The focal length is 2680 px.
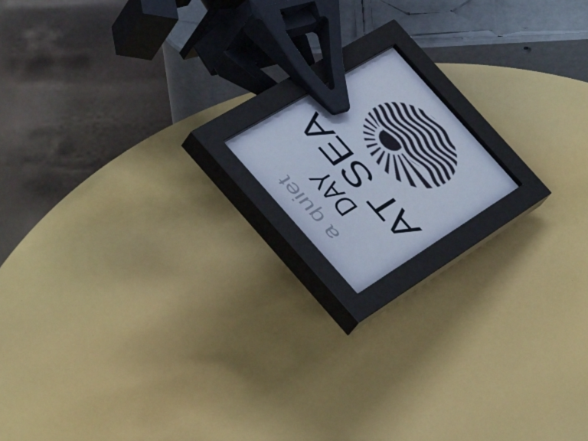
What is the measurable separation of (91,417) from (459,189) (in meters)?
0.271

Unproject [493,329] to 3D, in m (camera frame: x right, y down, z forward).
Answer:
(0.125, 0.068, 1.680)

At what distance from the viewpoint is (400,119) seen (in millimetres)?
1700

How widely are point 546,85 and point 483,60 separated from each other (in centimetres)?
66.1

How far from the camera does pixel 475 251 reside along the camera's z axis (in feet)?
5.640

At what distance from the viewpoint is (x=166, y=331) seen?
1.692 meters

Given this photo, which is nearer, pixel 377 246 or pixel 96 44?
pixel 377 246

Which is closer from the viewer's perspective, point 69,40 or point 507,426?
point 507,426

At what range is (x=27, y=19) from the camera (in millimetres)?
2838

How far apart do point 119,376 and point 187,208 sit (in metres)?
0.137

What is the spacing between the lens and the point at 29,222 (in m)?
2.668

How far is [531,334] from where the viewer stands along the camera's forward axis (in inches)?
66.01

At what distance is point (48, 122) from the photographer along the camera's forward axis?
274.8cm

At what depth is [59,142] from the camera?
2.730 metres

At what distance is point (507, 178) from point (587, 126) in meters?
0.094

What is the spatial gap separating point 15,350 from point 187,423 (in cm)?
12.5

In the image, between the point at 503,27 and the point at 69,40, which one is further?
the point at 69,40

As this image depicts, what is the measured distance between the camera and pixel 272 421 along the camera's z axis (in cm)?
164.6

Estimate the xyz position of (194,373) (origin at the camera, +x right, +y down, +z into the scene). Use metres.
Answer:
(-0.062, 0.095, 1.672)

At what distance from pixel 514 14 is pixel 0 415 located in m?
0.945

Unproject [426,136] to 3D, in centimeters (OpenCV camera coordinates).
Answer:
(8.4, -5.3, 170.2)

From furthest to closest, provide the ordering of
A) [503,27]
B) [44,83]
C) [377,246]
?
[44,83]
[503,27]
[377,246]

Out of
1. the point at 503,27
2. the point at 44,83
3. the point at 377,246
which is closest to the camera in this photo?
the point at 377,246
